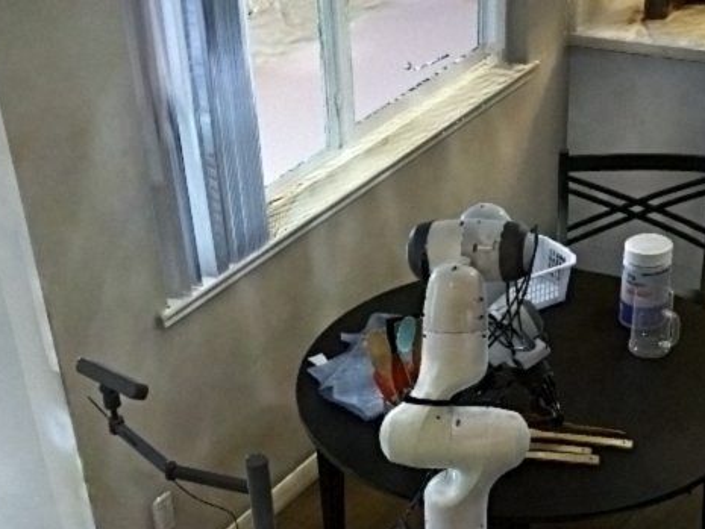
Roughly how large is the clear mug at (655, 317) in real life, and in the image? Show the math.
Physical span ≈ 16.9 cm
Opposite edges: (652, 357), (659, 285)
Span in the image = sqrt((659 - 652)^2 + (357 - 285)^2) = 72 px
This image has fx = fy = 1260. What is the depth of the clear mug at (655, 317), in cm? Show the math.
Distance from the camera = focal length * physical span / span in the image = 1260 * 16.9 / 72 = 295.8 cm
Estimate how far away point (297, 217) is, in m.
3.512
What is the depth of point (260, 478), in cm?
205.9
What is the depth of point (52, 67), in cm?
266.7
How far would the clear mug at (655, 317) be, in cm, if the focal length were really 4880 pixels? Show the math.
Distance from the camera = focal length * physical span / span in the image = 4880 * 16.9 / 72 = 1145.4 cm
